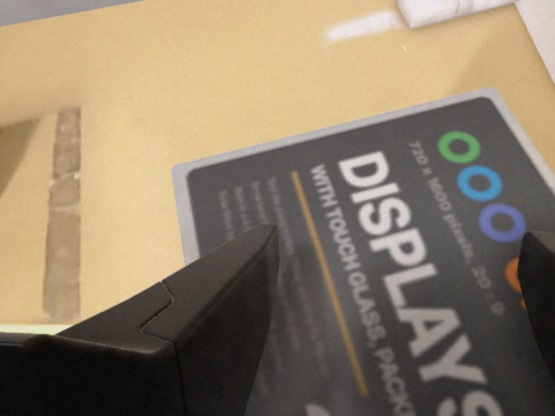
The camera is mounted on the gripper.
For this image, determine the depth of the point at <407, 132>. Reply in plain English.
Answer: The estimated depth of the point at <407, 132> from the camera is 14.5 cm.
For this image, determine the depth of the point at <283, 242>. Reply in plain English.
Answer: The estimated depth of the point at <283, 242> from the camera is 13.0 cm.
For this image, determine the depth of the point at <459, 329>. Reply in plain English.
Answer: The estimated depth of the point at <459, 329> from the camera is 11.3 cm.
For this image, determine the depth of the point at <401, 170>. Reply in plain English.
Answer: The estimated depth of the point at <401, 170> from the camera is 13.8 cm.
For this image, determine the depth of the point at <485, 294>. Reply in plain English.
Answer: The estimated depth of the point at <485, 294> from the camera is 11.6 cm.
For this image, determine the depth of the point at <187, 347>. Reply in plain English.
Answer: The estimated depth of the point at <187, 347> from the camera is 6.4 cm.
